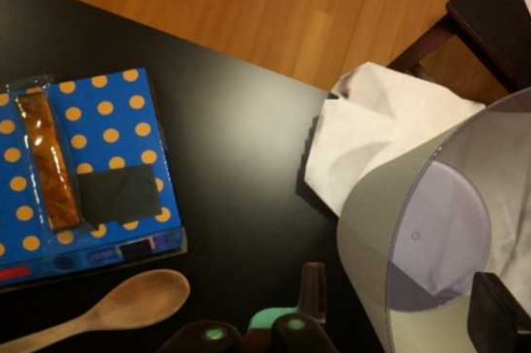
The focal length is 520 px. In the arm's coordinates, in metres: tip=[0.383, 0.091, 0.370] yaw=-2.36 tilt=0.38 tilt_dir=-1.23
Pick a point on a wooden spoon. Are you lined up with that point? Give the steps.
Wooden spoon: at (131, 309)
Where the gripper would land: (279, 242)
Gap right in the image ~ -0.136 m
Gap up in the image ~ -0.068 m
Image right, in the arm's axes = (cos(yaw), sin(yaw)) = (cos(-2.36), sin(-2.36)) = (-0.710, -0.704)
Image up, in the arm's axes = (-sin(yaw), cos(yaw)) = (0.704, -0.710)
Move = gap right * image right + gap up * image up = -0.136 * (-0.710, -0.704) + (-0.068) * (0.704, -0.710) = (0.049, 0.144) m
Target = tip + move = (0.383, 0.091) + (0.049, 0.144) = (0.432, 0.235) m
Distance to move = sqrt(0.049**2 + 0.144**2) = 0.152 m
Lined up (within 0.02 m)? 0.152 >= 0.02, so no
